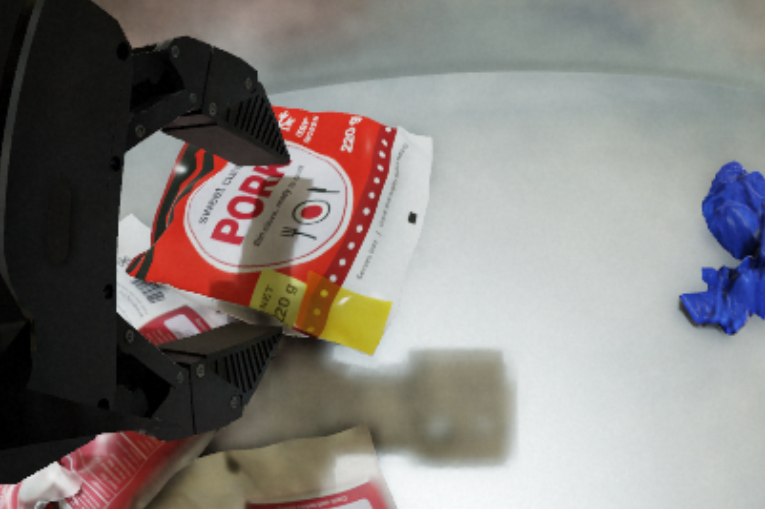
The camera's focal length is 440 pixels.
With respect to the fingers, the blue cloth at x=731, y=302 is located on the right.
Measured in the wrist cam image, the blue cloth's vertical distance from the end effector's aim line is 2.9 centimetres down.
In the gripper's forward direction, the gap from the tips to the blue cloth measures 1.4 centimetres.
